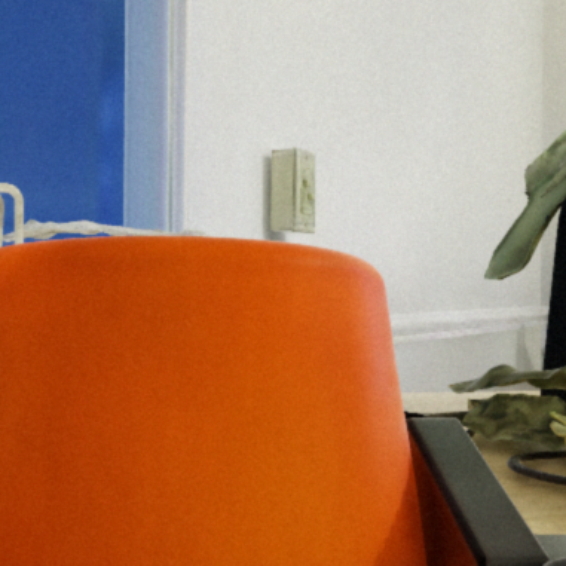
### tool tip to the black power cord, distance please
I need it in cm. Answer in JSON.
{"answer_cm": 42.9}

